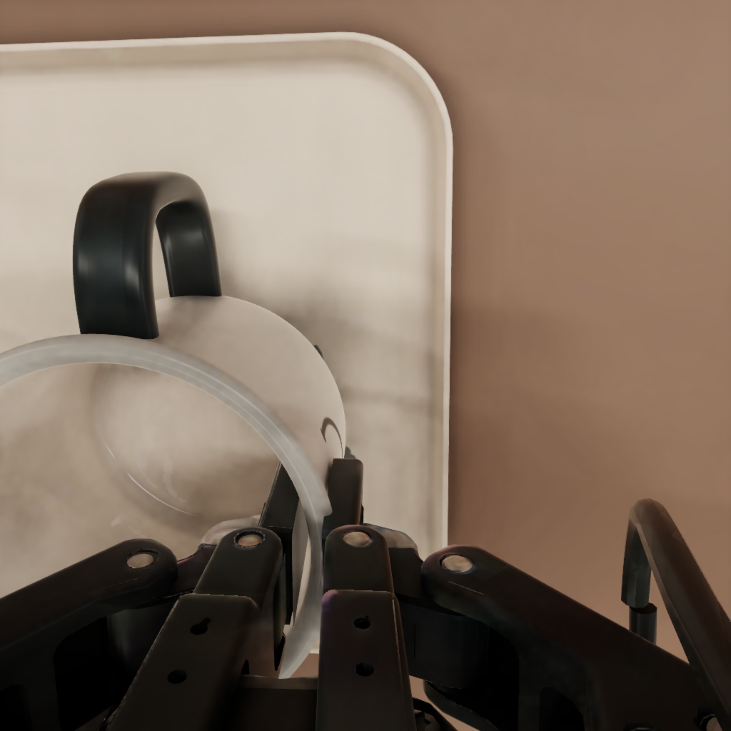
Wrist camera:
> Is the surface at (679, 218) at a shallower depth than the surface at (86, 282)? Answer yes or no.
No
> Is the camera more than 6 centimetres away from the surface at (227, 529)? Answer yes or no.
Yes
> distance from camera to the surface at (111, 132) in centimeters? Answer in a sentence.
The estimated depth of the surface at (111, 132) from the camera is 21.9 centimetres.
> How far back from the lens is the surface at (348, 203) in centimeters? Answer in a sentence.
The depth of the surface at (348, 203) is 22.0 centimetres.
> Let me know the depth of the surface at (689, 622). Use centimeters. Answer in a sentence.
Seen from the camera, the surface at (689, 622) lies at a depth of 6.1 centimetres.
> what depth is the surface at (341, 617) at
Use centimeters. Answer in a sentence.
In this image, the depth of the surface at (341, 617) is roughly 9.2 centimetres.
